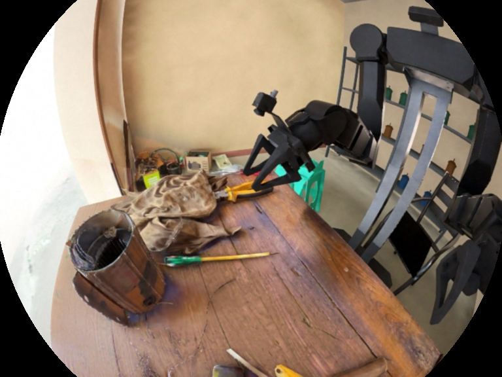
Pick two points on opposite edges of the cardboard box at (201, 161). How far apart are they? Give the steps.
True span ~ 31.1 cm
Edges: (186, 161), (211, 161)
Apparent span = 211 - 186 = 25 px
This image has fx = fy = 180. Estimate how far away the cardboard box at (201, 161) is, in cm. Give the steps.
Depth = focal length * true span / apparent span = 180 * 31.1 / 25 = 223.9 cm
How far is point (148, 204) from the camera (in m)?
0.382
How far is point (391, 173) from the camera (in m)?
0.490
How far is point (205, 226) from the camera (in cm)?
37.3
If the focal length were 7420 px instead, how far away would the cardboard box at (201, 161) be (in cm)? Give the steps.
Depth = focal length * true span / apparent span = 7420 * 31.1 / 25 = 9230.5 cm
